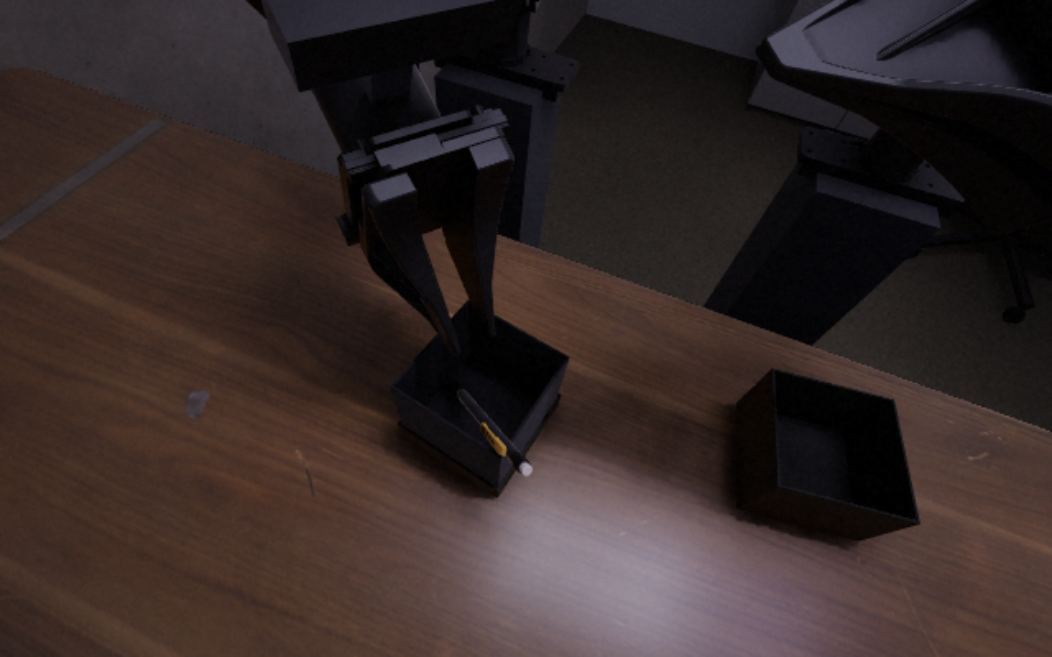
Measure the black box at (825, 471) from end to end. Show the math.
Actual span ≈ 10.3 cm
Edge pixels: (811, 528), (847, 387)
Span in pixels = √((847 − 811)² + (528 − 387)²) = 146 px
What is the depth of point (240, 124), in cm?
88.9
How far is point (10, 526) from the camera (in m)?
0.305
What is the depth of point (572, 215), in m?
1.769
